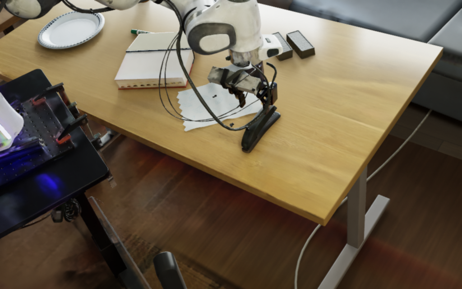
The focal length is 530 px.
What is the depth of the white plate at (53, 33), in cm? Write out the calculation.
Real size: about 26.3 cm
Opposite edges: (37, 40), (104, 18)
Size in pixels = sqrt((104 - 37)^2 + (40 - 18)^2) = 71 px
Depth = focal length * real size / size in pixels = 530 * 26.3 / 71 = 196.3 cm
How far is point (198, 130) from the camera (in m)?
1.572
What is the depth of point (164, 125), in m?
1.610
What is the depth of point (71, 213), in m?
1.582
